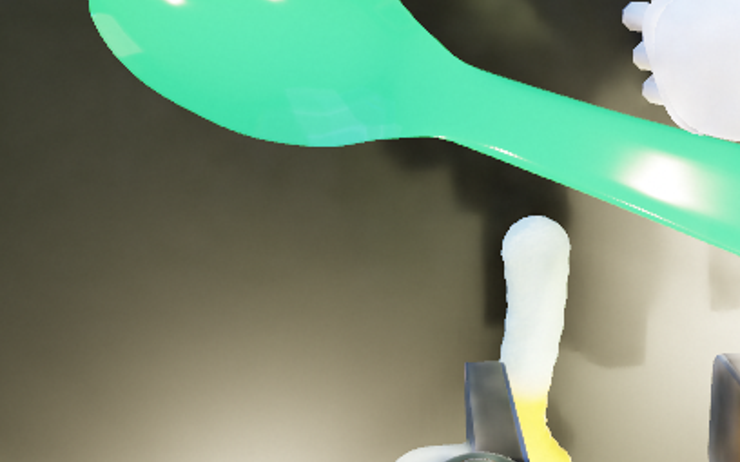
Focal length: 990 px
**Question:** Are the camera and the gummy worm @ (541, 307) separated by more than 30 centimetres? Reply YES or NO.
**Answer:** NO.

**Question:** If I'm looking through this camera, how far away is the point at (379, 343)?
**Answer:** ~18.8 centimetres.

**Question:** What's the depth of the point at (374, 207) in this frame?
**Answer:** ~18.1 centimetres.

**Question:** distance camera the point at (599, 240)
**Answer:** ~18.2 centimetres.

